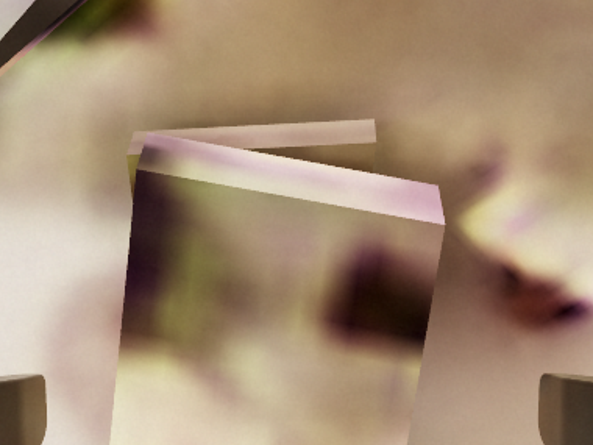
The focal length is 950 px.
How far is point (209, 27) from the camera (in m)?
0.176
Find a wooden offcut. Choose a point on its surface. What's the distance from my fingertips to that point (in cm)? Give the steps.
Where the fingertips would meet: at (292, 395), depth ~ 16.6 cm
Wooden offcut: at (244, 333), depth ~ 17.3 cm
Forward = object depth - fingertip depth = 17.3 - 16.6 = 0.7 cm
Right of the fingertips ~ -0.9 cm
Down from the fingertips ~ -0.9 cm
Distance = sqrt(forward**2 + right**2 + down**2) = sqrt(0.7**2 + (-0.9)**2 + (-0.9)**2) = 1.5 cm
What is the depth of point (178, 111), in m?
0.185
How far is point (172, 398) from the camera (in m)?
0.181
